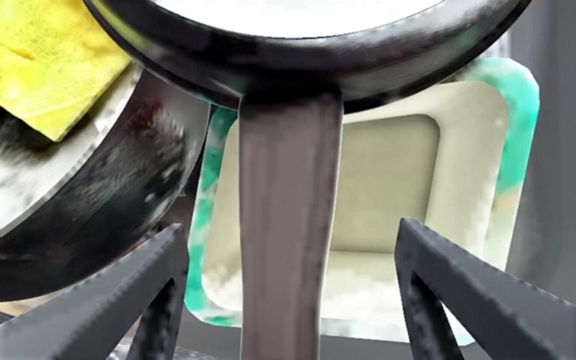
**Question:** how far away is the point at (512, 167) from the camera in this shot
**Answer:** 13.3 cm.

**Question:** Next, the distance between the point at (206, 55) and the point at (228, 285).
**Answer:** 9.8 cm.

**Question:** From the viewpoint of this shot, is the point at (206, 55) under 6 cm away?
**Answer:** No.

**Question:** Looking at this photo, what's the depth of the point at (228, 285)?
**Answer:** 17.1 cm.

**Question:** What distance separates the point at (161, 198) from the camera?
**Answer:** 17.7 cm.

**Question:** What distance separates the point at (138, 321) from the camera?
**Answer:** 21.3 cm.

